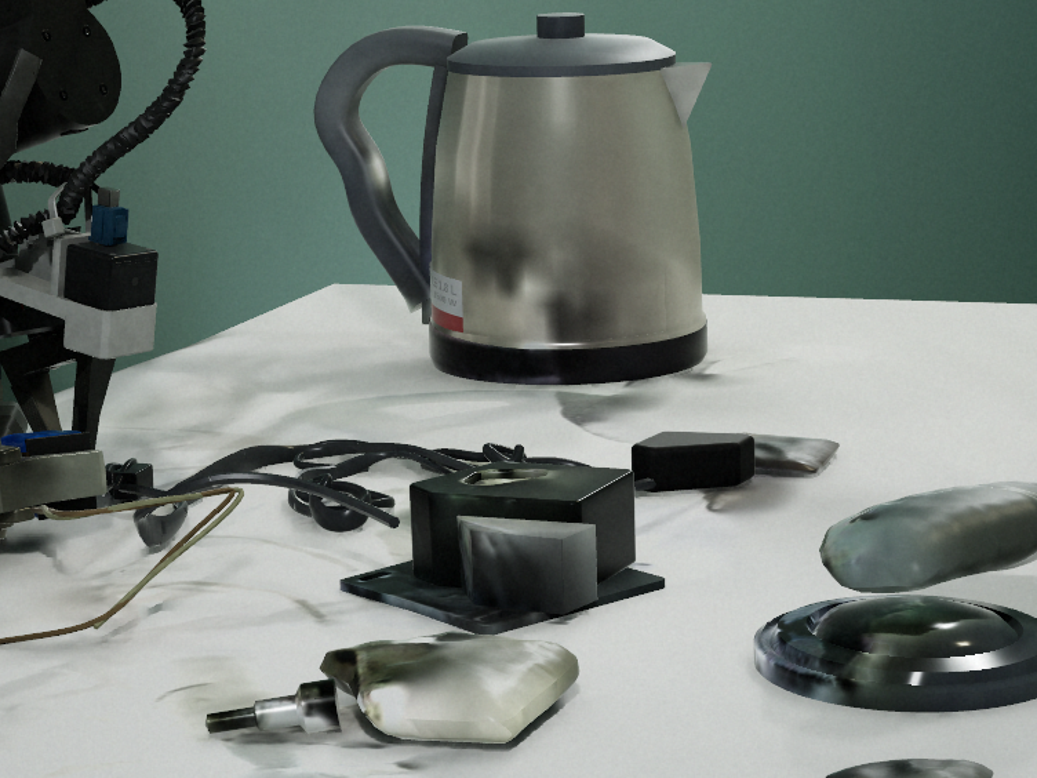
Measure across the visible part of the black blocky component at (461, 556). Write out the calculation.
True size ~ 13.0 cm
Endpoints: (339, 587), (635, 513)
Size in the image = sqrt((635 - 339)**2 + (587 - 513)**2) = 305 px
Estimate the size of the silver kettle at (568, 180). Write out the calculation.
True size ~ 21.6 cm
Endpoints: (341, 180), (693, 180)
Size in the image = 693 - 341 = 352 px
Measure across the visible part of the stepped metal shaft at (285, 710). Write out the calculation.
True size ~ 4.9 cm
Endpoints: (205, 724), (338, 702)
Size in the image = sqrt((338 - 205)**2 + (724 - 702)**2) = 135 px
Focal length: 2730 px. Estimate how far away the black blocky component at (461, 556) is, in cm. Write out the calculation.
Distance = focal length * true size / size in the image = 2730 * 13.0 / 305 = 116.4 cm
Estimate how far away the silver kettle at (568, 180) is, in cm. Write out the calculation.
Distance = focal length * true size / size in the image = 2730 * 21.6 / 352 = 167.5 cm
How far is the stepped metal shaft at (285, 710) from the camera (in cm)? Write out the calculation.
Distance = focal length * true size / size in the image = 2730 * 4.9 / 135 = 99.1 cm
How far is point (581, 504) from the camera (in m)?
1.126
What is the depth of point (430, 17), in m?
2.218
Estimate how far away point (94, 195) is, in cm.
192.7
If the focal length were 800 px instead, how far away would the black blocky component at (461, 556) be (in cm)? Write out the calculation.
Distance = focal length * true size / size in the image = 800 * 13.0 / 305 = 34.1 cm
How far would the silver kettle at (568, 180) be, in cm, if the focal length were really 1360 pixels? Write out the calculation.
Distance = focal length * true size / size in the image = 1360 * 21.6 / 352 = 83.5 cm
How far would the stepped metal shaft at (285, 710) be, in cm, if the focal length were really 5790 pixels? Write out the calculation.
Distance = focal length * true size / size in the image = 5790 * 4.9 / 135 = 210.2 cm
